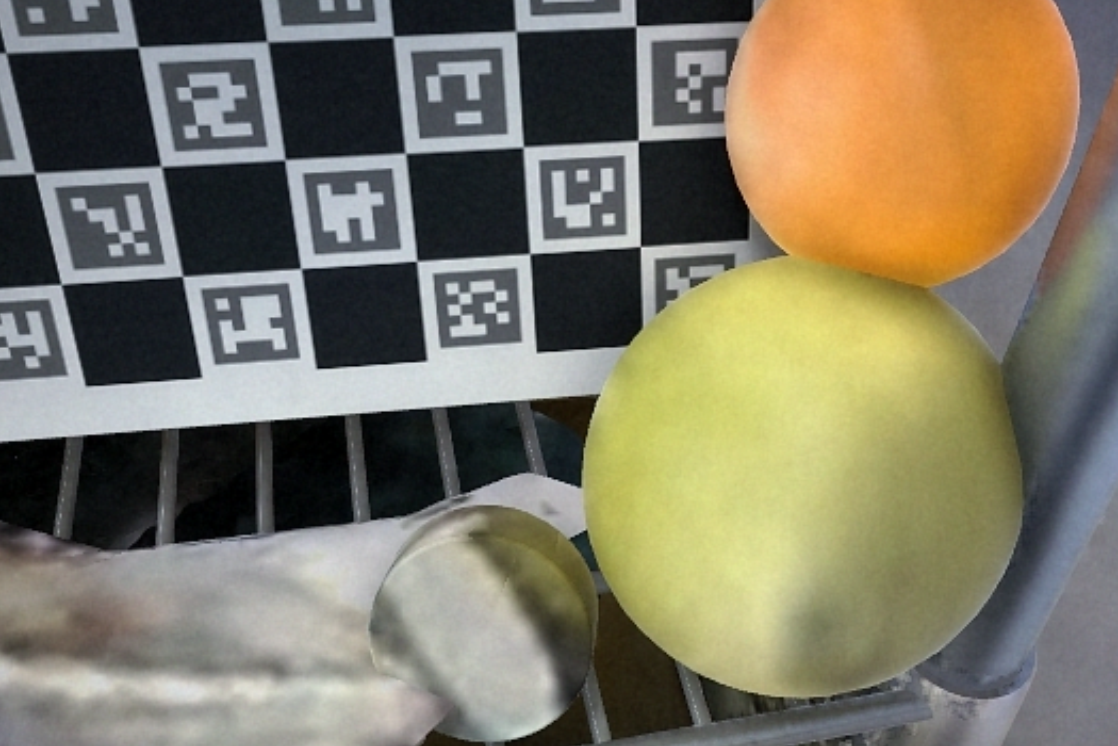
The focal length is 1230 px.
[request] Grasp planning: width of the yellow-green ball?
[reply] Approximately 7.2 cm.
[request] I'd like the distance from the camera to the toy orange.
[reply] Depth: 18.4 cm.
